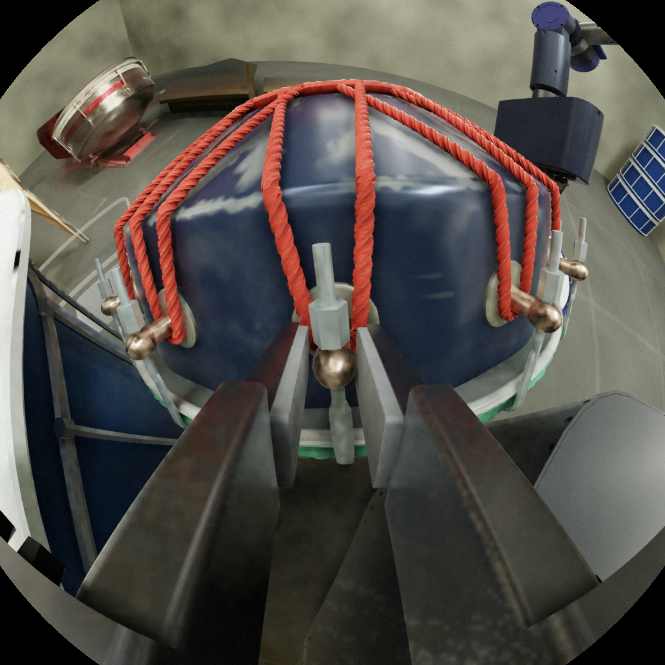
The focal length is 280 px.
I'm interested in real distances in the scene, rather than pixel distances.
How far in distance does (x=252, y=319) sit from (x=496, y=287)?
0.10 m

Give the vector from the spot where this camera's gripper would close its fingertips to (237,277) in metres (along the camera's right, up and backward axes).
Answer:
(-0.034, 0.026, -0.005)

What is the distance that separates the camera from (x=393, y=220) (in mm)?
84

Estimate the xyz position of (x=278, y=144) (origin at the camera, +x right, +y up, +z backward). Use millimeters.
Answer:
(-21, 72, -89)

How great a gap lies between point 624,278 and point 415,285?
145.7 centimetres

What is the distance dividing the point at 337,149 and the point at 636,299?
1496 millimetres

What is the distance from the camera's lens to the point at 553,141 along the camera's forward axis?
0.547 ft

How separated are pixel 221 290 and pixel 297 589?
579mm

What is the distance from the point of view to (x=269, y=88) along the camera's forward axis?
79.9 cm

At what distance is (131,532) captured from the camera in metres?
0.01

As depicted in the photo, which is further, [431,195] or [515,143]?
[515,143]

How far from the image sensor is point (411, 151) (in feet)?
0.30

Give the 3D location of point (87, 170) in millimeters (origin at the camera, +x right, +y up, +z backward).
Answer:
(-1240, 820, -854)

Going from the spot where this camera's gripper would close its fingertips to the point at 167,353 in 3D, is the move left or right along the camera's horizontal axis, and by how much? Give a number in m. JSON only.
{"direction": "left", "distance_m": 0.098}

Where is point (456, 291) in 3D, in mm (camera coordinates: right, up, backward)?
(47, 15, -98)

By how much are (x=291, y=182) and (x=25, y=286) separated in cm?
12.3

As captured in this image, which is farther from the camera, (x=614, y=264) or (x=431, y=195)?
(x=614, y=264)

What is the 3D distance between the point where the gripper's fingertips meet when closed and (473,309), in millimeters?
62

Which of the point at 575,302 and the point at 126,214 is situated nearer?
the point at 126,214

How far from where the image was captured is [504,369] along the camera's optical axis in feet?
0.42

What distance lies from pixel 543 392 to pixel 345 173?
72.6 centimetres

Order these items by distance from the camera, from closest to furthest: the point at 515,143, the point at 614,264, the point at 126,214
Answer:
the point at 126,214 < the point at 515,143 < the point at 614,264

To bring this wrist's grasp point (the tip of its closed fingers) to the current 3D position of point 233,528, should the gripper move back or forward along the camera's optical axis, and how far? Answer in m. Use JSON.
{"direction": "back", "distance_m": 0.069}

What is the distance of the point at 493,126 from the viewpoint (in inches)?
44.00

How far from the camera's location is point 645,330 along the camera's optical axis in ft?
2.15

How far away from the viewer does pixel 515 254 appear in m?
0.10

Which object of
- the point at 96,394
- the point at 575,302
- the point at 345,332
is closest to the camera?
the point at 345,332
